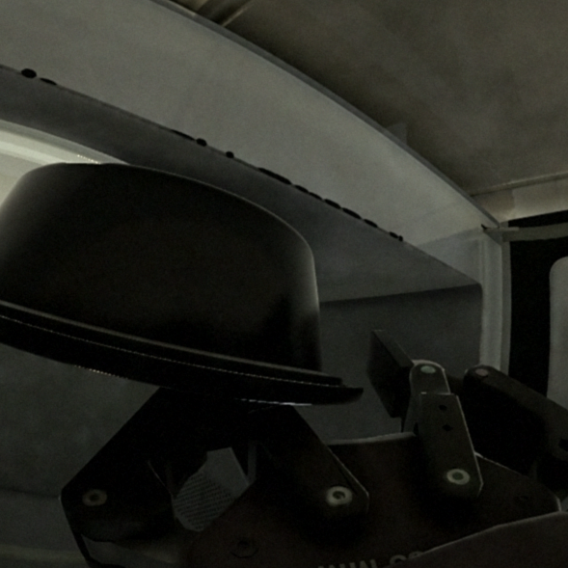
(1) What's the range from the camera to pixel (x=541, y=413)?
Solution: about 3.7 inches
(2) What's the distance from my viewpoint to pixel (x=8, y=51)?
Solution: about 2.3 inches
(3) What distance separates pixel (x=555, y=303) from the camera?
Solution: about 5.9 inches
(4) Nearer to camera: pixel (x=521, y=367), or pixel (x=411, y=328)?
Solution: pixel (x=521, y=367)
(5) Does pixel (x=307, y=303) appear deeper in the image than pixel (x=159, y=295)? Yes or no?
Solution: yes
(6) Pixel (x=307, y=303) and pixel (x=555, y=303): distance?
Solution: about 4.6 inches
